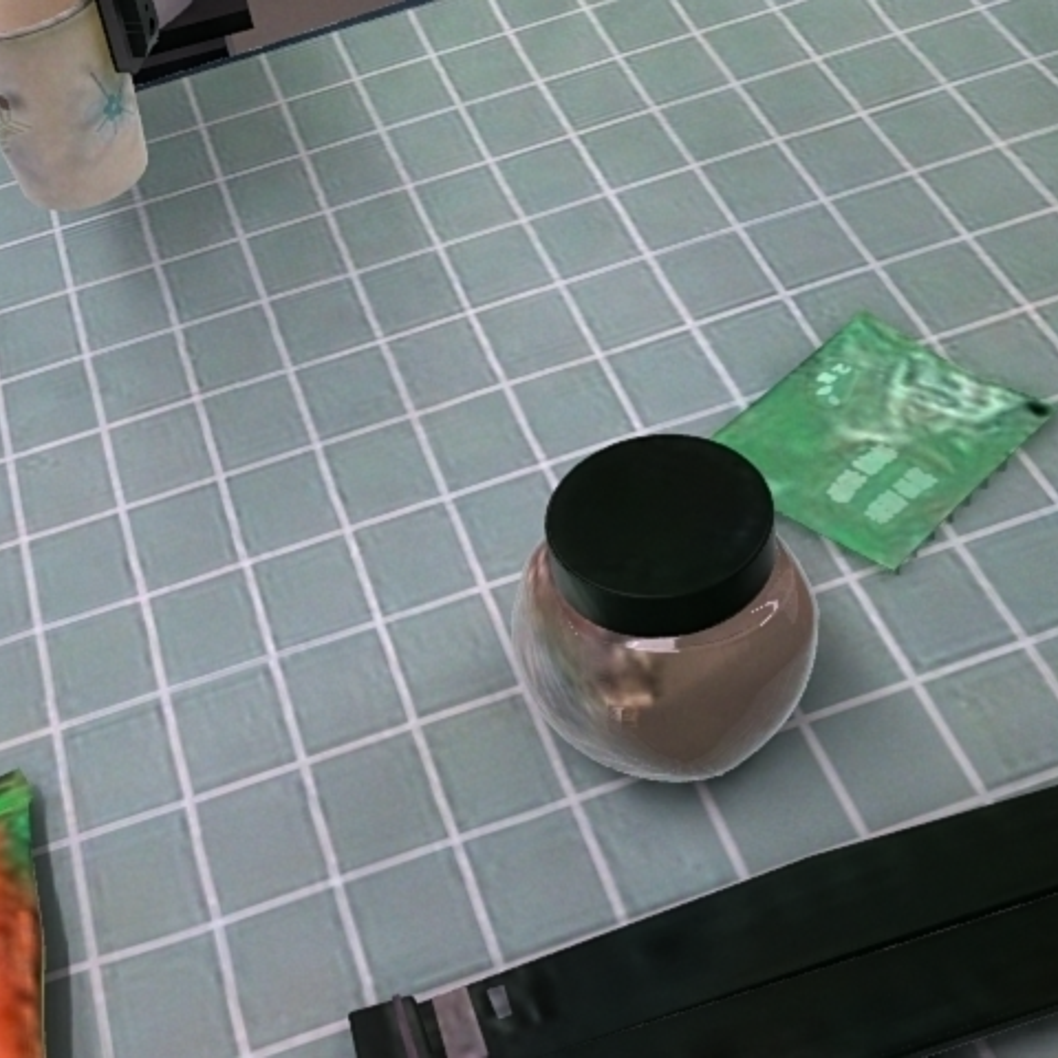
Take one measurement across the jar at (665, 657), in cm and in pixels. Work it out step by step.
Physical span: about 9.1 cm
Opposite edges: (515, 659), (815, 657)
Span in the image = sqrt((815 - 515)^2 + (659 - 657)^2) = 300 px
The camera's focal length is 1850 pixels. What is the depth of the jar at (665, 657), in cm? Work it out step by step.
Depth = focal length * physical span / span in the image = 1850 * 9.1 / 300 = 56.1 cm
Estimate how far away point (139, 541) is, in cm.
67.9
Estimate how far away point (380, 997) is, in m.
0.53
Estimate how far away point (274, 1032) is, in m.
0.53
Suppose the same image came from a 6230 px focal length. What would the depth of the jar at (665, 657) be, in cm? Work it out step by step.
Depth = focal length * physical span / span in the image = 6230 * 9.1 / 300 = 189.0 cm
